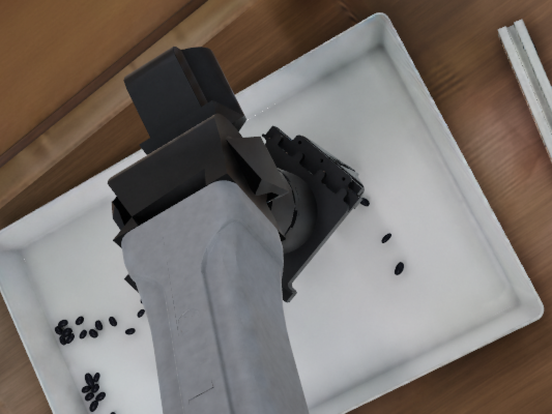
Prompt: What is the depth value of point (503, 201) (centimetres)? Number only.
Response: 70.5

Prompt: Camera-to-point (124, 411) range (centimetres)? Number only.
Response: 77.7

Prompt: Tell me the distance from the viewpoint to point (385, 365). Measure in centimetres. Number only.
Response: 72.0

Prompt: the depth at point (344, 350) (centimetres)? Number only.
Response: 72.9

Prompt: Give me the depth of point (290, 55). Measure in centimetres. Number only.
Response: 75.8

Prompt: Depth of point (518, 401) from the viewer (centimetres)? Number only.
Response: 69.4

Prompt: 40 centimetres — is point (79, 76) closer than that to the camera?
Response: No.

